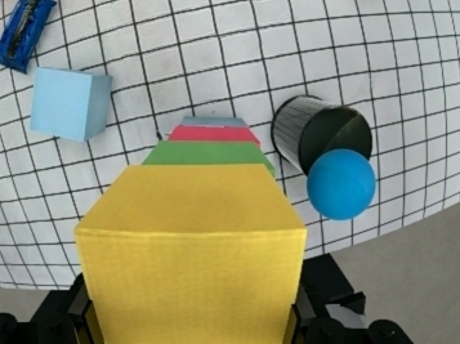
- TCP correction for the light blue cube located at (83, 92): Left by 5 in, up by 3 in.
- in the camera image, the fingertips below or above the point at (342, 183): Below.
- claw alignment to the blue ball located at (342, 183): Right by 4 in, up by 0 in.
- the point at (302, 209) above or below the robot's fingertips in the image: Above.
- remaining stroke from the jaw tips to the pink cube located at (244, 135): 5 in.
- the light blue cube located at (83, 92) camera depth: 11 in.
